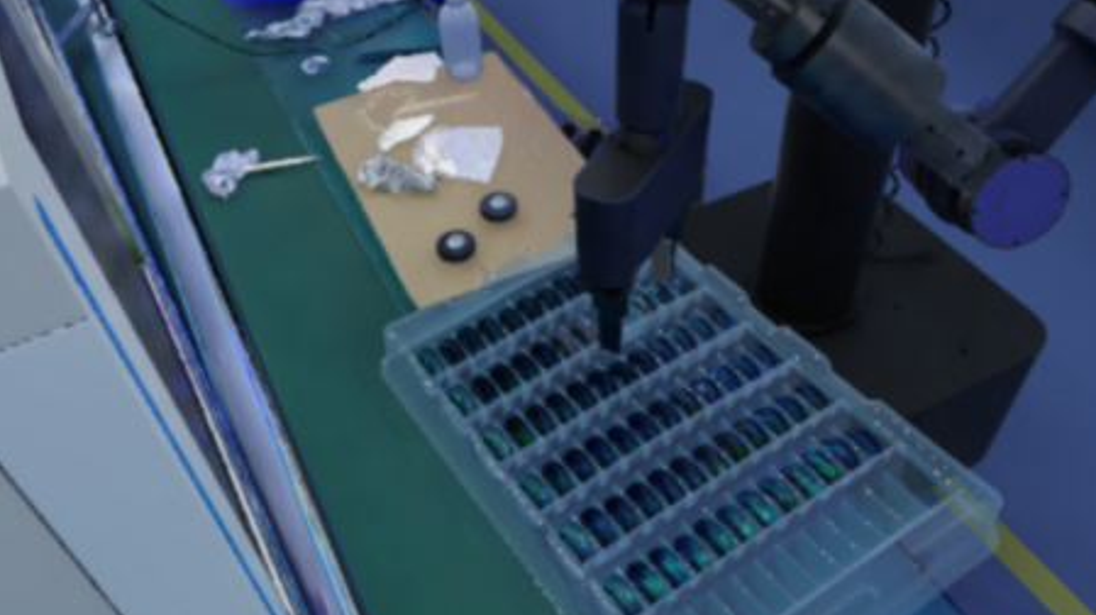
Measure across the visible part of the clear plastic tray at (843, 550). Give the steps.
Physical span ≈ 32.3 cm
Edge pixels: (525, 566), (811, 346)
Apparent span = √((811 − 525)² + (566 − 346)²) = 361 px
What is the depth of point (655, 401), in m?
0.834
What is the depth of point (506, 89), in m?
1.221
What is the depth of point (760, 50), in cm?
63.1
